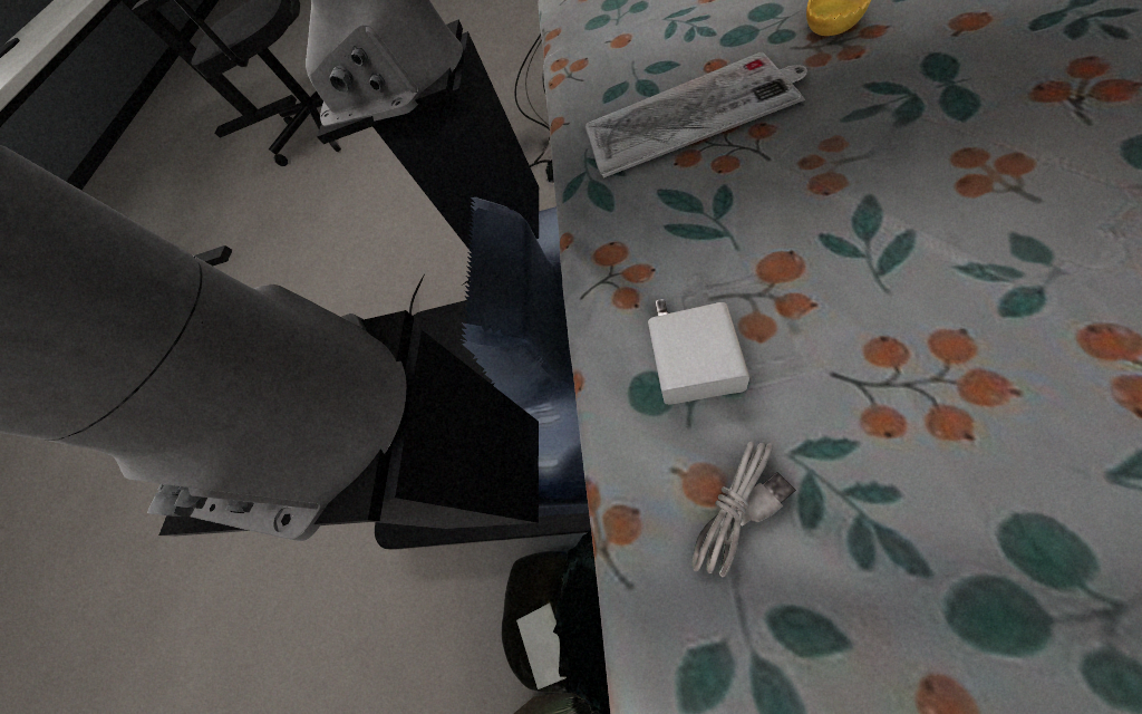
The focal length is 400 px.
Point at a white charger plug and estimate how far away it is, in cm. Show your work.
Pixel: (703, 364)
Endpoints: (690, 309), (708, 397)
Apparent size = sqrt((708 - 690)^2 + (397 - 309)^2) = 90 px
Actual size: about 5.4 cm
Depth = focal length * actual size / apparent size = 400 * 5.4 / 90 = 24.0 cm
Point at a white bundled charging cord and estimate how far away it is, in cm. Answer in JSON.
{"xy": [752, 497], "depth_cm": 20.8}
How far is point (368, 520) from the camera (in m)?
0.270
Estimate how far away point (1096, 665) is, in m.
0.158
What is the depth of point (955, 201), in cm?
25.4
